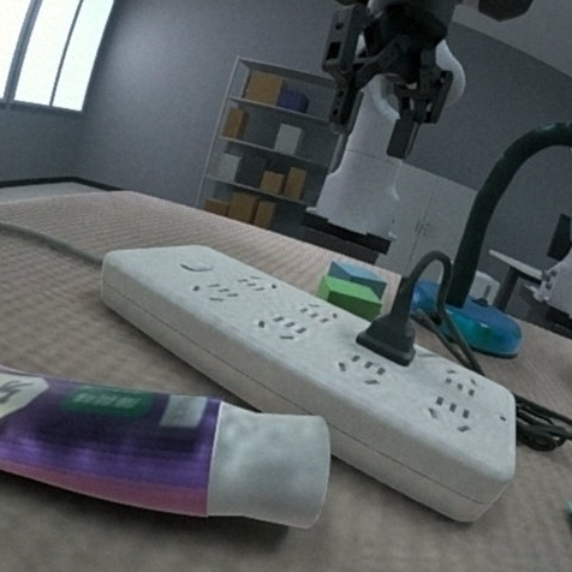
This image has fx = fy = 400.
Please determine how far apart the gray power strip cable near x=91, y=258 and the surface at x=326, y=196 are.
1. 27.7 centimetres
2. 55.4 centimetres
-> 2
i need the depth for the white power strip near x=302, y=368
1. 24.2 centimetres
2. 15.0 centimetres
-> 2
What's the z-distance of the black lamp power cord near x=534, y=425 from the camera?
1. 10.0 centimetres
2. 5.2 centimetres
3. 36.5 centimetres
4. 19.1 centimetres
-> 4
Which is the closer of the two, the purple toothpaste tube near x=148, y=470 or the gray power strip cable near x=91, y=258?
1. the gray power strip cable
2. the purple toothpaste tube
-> 2
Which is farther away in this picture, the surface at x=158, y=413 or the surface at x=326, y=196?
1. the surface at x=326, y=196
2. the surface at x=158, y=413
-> 1
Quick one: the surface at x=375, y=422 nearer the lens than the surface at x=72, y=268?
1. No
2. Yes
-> 2
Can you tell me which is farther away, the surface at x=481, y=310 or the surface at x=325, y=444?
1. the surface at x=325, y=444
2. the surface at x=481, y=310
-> 2
